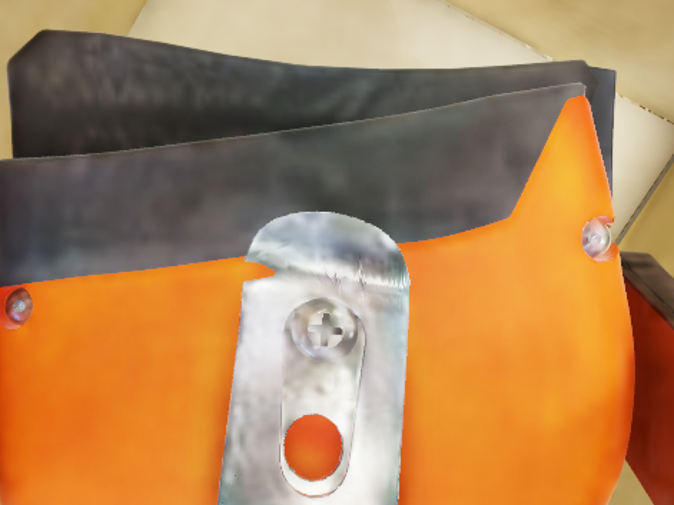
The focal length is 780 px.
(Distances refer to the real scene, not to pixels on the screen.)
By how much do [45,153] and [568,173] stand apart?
0.063 m

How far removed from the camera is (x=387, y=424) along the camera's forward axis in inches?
3.42

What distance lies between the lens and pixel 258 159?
3.59 inches

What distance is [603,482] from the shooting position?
0.309 ft

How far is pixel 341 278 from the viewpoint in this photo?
0.296ft

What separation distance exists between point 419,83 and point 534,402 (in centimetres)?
4.0

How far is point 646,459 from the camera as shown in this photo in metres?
0.099

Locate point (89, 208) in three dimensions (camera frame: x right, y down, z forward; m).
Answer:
(-0.029, -0.005, 0.089)

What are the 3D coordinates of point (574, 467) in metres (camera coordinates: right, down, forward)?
(0.027, 0.024, 0.093)

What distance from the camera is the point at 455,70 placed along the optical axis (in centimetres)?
9.9

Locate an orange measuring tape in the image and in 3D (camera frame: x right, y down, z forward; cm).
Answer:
(369, 239), at (0.4, -0.2, 8.9)

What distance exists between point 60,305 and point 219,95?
0.032 meters

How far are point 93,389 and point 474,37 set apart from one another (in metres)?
0.240

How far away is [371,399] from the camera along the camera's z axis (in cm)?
8.7

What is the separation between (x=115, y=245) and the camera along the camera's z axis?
0.089m
